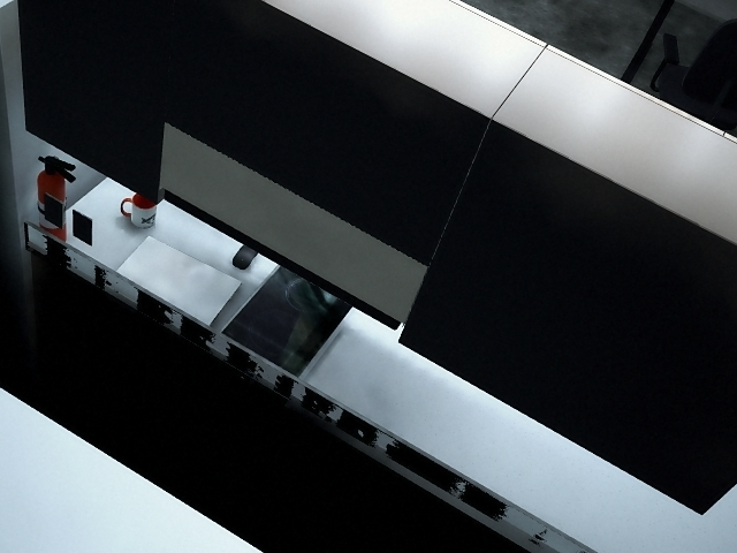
Euclidean the spot at (364, 493)–the white mug at (145, 218) - 1.2 meters.
closer to viewer the spot at (19, 242) vs the spot at (714, 188) - The spot at (714, 188).
3D distance between the spot at (248, 368) and the spot at (113, 248) - 0.6 meters.
the white mug at (145, 218) camera depth - 3.1 meters.
the spot at (364, 493) camera range - 3.0 meters.
the spot at (19, 242)–the spot at (714, 188) distance - 2.2 meters.
sensor-to-spot at (594, 546) distance - 2.7 meters.
range to the spot at (113, 248) - 3.0 meters.
